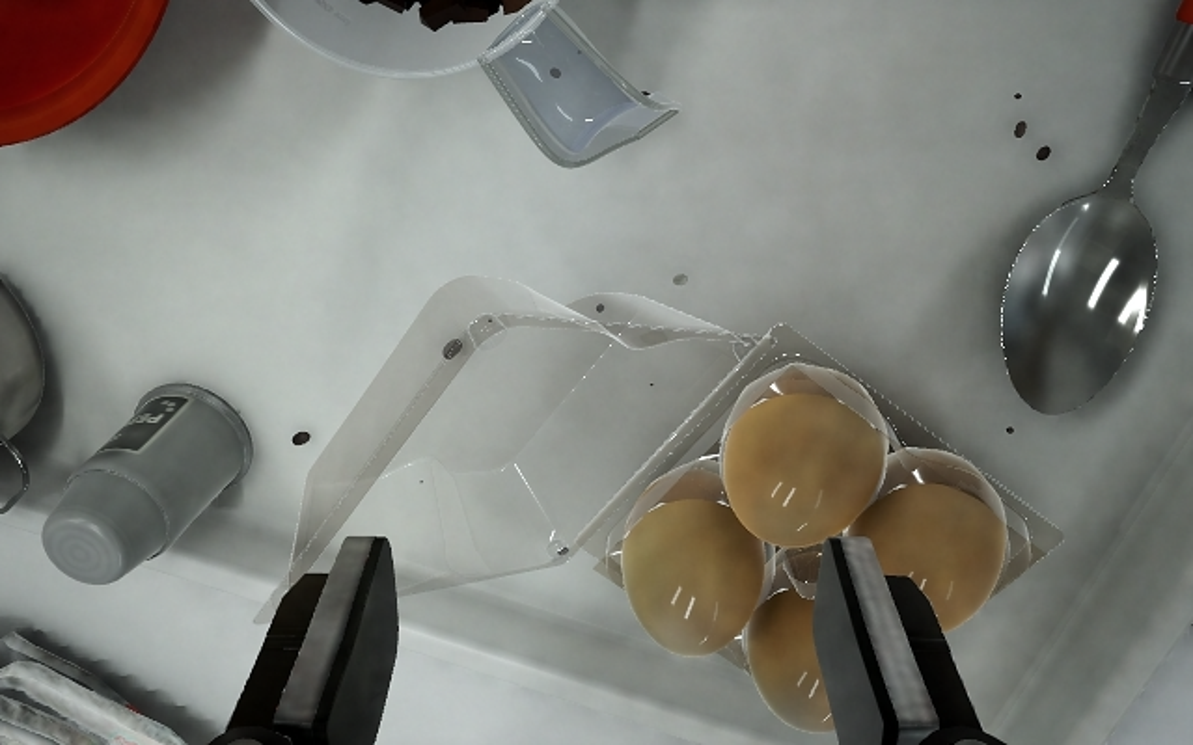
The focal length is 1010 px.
The true length of the small grey shaker, not its pixel size, is 78mm.
Looking through the camera, the red handled spoon is about 291mm away.
The small grey shaker is roughly 39mm across.
